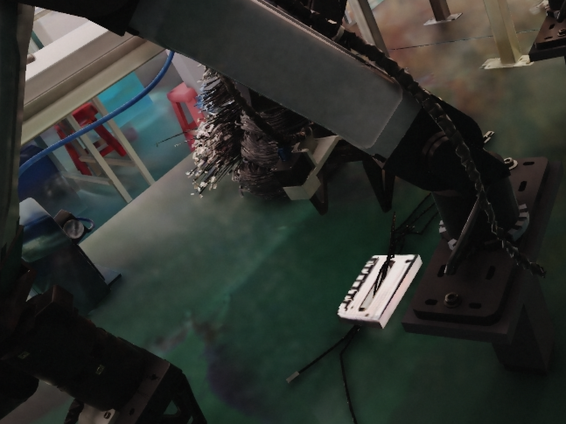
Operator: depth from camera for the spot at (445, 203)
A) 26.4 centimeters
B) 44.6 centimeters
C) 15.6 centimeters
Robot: B
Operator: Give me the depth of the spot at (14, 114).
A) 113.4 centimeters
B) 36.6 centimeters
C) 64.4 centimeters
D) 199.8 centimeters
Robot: B
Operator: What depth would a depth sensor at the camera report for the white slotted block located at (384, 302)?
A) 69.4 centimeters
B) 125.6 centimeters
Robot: A
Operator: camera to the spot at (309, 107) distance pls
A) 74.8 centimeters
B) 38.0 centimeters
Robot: B
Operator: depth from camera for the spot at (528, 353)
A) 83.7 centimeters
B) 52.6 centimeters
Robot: B
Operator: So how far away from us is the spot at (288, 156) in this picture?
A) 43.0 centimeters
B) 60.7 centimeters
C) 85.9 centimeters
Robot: B
